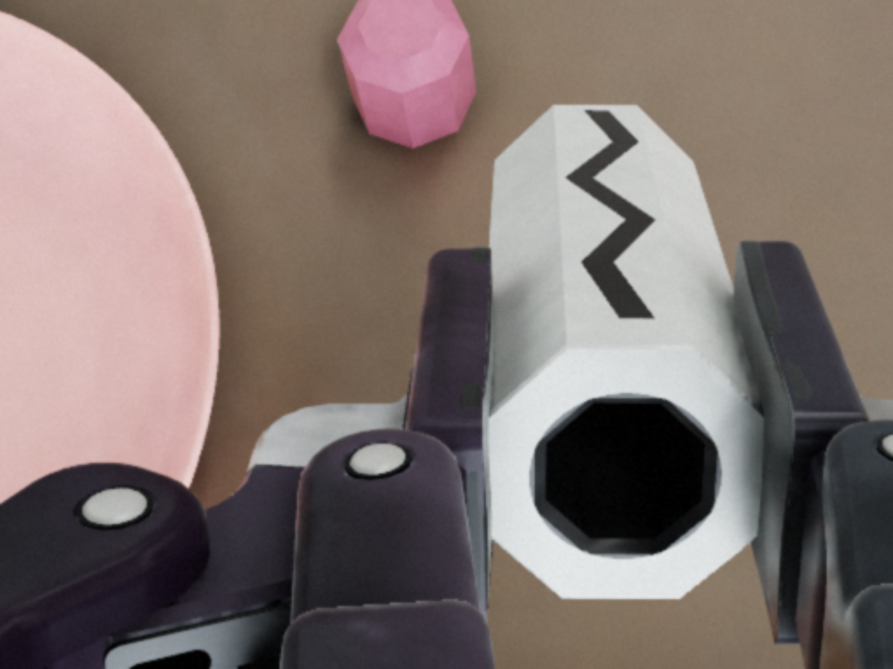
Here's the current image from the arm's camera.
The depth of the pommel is 32.6 cm.
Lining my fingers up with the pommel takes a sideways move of 4.1 cm to the left.
